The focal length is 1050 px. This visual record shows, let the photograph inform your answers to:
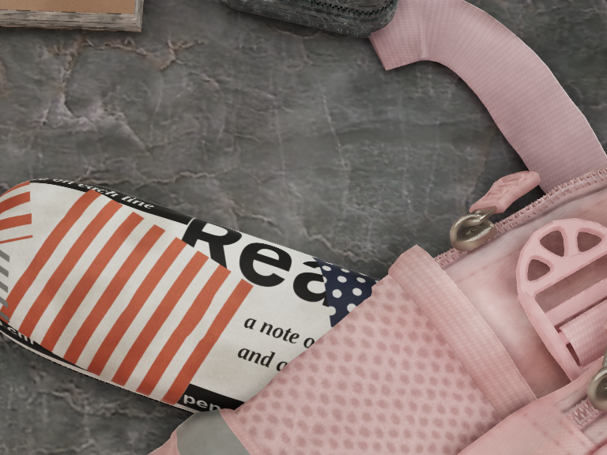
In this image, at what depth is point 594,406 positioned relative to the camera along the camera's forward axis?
254mm

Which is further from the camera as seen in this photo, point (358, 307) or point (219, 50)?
point (219, 50)

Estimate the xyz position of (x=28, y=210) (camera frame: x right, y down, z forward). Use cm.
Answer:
(-7.6, -0.5, 29.2)

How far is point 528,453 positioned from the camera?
257mm

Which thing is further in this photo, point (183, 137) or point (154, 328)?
point (183, 137)

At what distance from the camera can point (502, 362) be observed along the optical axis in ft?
0.889

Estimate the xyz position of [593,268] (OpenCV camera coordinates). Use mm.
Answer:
(79, 11, 285)

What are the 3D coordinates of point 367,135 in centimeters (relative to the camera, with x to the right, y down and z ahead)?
(2.0, -3.0, 33.7)

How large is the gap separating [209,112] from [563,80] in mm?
115

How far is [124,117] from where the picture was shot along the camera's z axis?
0.340m

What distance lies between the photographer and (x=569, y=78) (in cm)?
34.0

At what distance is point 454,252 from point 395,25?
8.9 centimetres

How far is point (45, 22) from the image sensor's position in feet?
1.118

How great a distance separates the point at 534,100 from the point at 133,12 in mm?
130

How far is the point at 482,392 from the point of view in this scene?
272 mm

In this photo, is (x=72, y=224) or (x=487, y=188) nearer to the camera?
(x=72, y=224)

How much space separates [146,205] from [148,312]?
0.032 m

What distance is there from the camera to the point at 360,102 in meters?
0.340

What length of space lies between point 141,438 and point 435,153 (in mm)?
128

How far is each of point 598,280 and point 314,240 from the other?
9.0 cm

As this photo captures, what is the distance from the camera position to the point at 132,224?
289 mm
